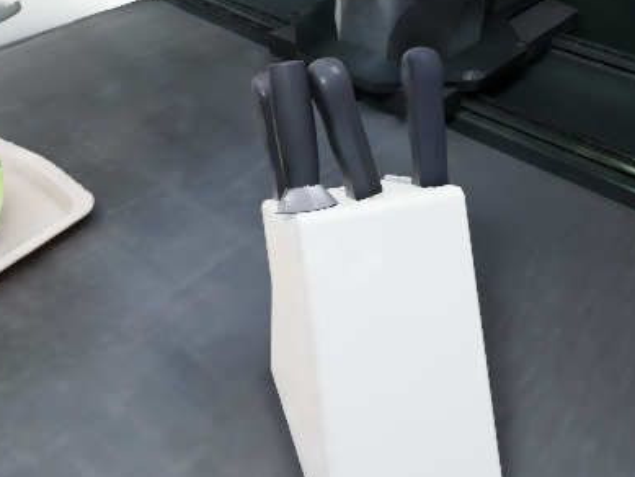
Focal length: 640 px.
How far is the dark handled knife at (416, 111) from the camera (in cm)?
25.3
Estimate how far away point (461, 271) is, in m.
0.248
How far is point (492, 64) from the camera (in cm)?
54.2
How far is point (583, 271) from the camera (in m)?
0.401
